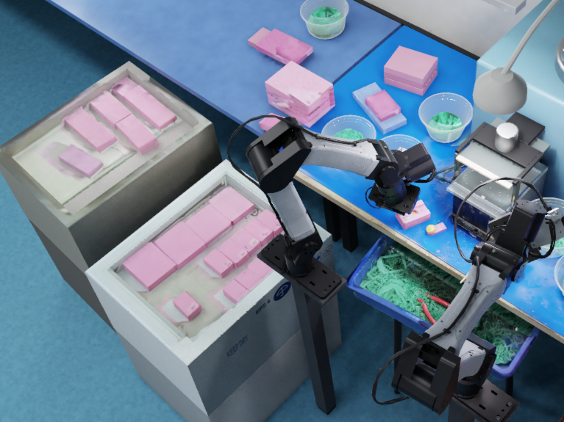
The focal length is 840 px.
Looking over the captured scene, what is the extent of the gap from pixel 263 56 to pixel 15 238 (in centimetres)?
125.2

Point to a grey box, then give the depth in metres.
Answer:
(253,404), 2.400 metres

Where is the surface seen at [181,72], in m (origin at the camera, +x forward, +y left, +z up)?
(2.414, 0.286, 0.395)

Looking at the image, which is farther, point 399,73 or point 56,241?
point 56,241

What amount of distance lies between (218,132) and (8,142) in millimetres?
1002

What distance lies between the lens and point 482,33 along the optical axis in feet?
7.456

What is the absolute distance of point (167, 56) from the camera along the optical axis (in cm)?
246.1

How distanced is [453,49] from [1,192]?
5.959 ft

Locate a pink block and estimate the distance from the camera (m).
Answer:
[414, 70], 2.215 m

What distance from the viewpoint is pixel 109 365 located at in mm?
2707

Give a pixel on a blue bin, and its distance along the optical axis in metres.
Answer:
(360, 273), 2.012 metres

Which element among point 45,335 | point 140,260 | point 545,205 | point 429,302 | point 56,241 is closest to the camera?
point 545,205

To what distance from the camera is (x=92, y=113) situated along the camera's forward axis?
2552 mm

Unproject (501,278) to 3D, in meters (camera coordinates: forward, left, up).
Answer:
(1.414, -0.371, -0.114)

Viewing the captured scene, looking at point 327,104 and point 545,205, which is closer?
point 545,205

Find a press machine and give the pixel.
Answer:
[508,149]

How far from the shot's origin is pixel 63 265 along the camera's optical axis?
2.718 metres

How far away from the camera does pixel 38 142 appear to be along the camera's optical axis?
249.6 cm

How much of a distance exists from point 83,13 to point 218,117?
2.704ft

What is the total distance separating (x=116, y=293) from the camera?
2.150 meters

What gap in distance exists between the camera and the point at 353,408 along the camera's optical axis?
2.515 meters
